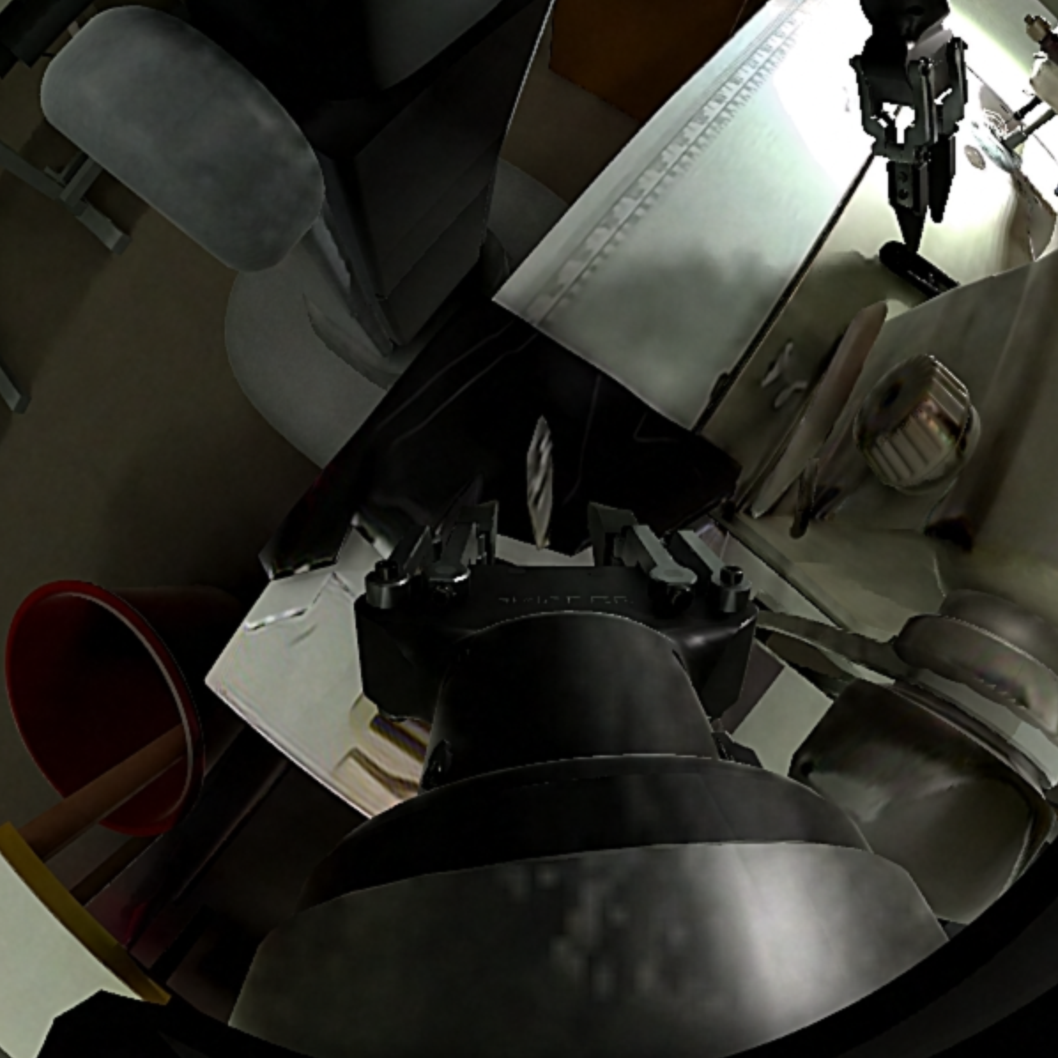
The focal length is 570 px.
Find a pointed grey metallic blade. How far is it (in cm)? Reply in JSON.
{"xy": [542, 475], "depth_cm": 25.5}
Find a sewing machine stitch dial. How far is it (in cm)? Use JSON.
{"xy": [919, 420], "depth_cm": 12.8}
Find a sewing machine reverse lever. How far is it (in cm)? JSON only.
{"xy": [858, 342], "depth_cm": 19.5}
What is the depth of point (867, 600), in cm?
22.2
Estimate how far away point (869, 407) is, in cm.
15.6
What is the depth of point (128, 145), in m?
0.13
